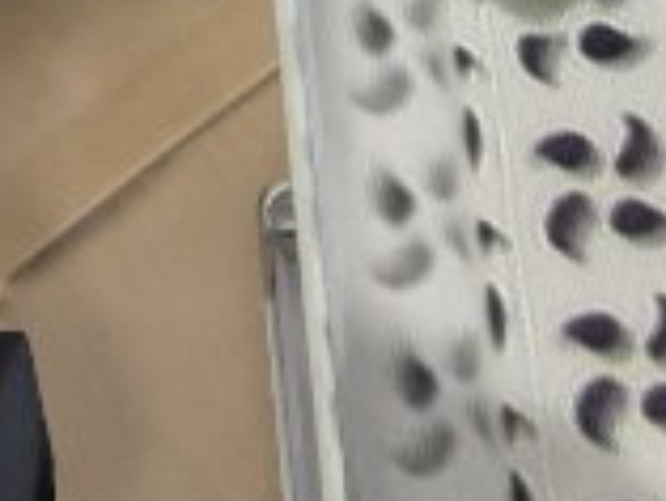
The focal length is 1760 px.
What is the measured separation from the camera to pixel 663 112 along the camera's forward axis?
9.49 inches

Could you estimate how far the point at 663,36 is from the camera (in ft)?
0.801

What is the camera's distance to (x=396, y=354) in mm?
233

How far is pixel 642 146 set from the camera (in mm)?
240

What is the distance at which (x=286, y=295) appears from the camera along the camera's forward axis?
0.476 m

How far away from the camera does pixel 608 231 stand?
0.236 m

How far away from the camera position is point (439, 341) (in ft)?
0.764
